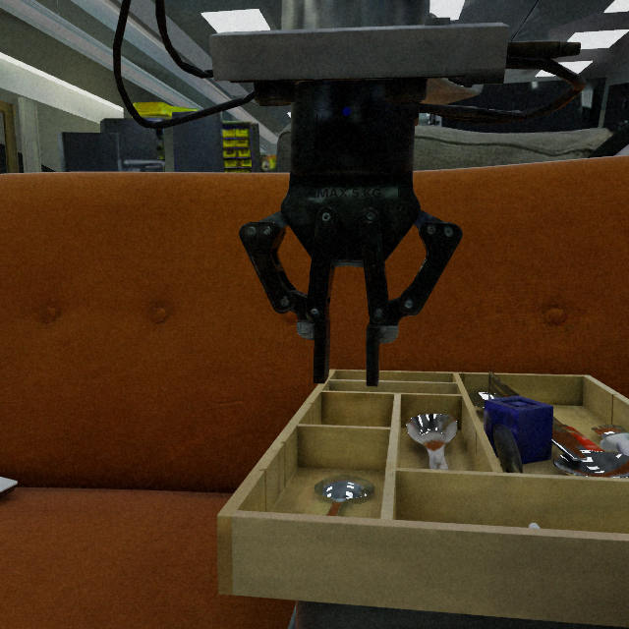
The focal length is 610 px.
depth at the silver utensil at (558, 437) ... 19.9 in.
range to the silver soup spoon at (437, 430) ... 22.3 in.
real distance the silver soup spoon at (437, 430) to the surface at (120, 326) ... 19.0 in.
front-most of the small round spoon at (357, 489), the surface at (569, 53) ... The surface at (569, 53).
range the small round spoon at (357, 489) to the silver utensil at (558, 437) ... 7.7 in.
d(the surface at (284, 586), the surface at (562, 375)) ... 19.6 in.
